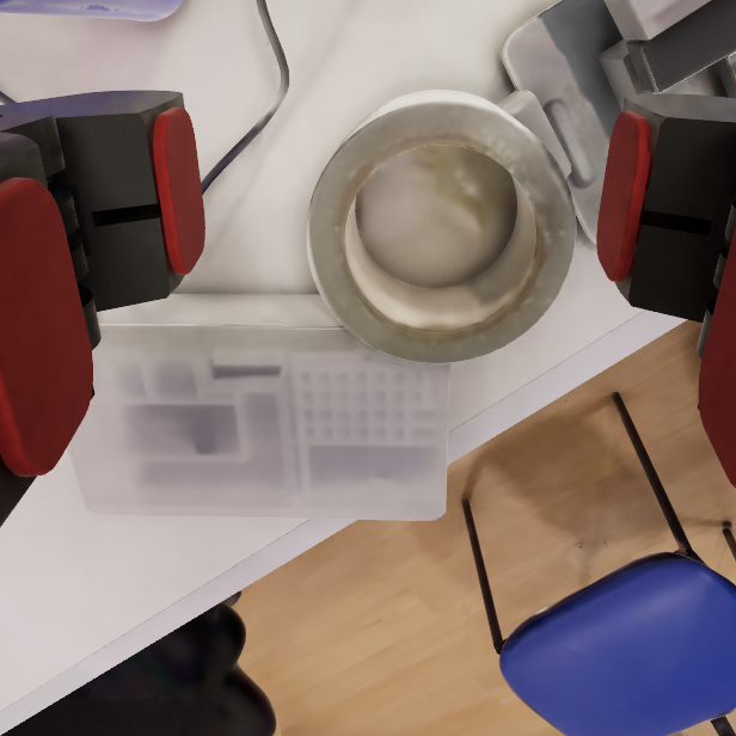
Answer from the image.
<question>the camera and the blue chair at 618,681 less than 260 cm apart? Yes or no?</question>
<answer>Yes.</answer>
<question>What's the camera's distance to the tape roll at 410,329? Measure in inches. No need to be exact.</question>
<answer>Somewhere near 11 in.</answer>
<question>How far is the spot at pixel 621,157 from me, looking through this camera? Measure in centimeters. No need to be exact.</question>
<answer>Somewhere near 14 cm.</answer>
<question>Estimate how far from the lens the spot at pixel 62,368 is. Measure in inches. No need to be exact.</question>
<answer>It's 3 in away.</answer>
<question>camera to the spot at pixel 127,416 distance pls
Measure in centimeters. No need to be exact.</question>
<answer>About 31 cm from the camera.</answer>
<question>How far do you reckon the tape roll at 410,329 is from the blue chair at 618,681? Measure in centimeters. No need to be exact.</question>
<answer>The distance is about 110 cm.</answer>
